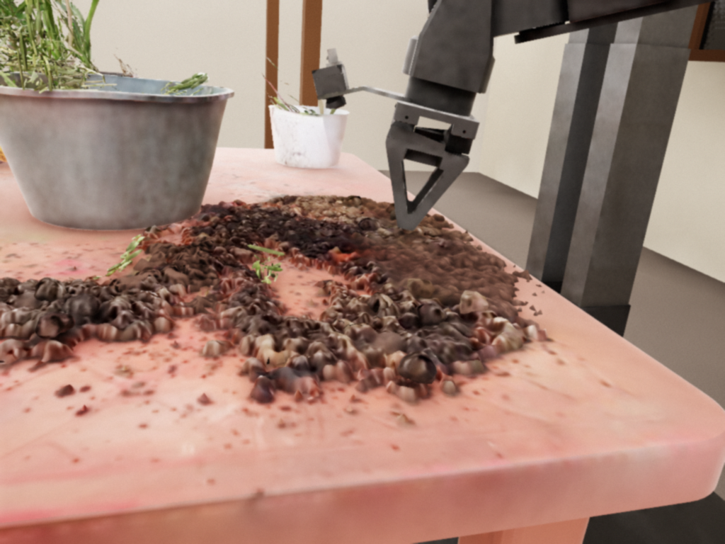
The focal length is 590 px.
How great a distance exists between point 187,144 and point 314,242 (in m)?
0.139

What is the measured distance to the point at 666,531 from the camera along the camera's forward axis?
0.889 m

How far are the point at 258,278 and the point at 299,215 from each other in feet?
0.506

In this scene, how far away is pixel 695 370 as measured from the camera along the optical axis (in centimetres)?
192.3

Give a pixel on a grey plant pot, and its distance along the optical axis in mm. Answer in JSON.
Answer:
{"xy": [167, 142], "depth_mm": 491}

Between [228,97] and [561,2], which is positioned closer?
[561,2]

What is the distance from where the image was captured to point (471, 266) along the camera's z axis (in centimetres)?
48.0

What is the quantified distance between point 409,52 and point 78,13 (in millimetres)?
662

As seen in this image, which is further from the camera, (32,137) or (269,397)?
(32,137)

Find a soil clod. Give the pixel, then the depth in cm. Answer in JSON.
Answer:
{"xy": [426, 370], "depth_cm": 28.9}

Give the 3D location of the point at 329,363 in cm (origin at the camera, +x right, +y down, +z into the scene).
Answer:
(-1.7, 4.8, 31.2)

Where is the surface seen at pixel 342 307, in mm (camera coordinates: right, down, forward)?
(-13, 23, 383)

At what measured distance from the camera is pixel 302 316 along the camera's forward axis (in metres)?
0.364

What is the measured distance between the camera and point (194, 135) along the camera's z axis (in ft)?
1.674

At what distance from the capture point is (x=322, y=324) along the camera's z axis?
1.128 feet

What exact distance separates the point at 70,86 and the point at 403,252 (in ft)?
1.110

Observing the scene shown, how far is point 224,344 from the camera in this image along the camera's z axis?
328 mm

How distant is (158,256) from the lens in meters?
0.450

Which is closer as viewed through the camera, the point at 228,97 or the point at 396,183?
the point at 396,183
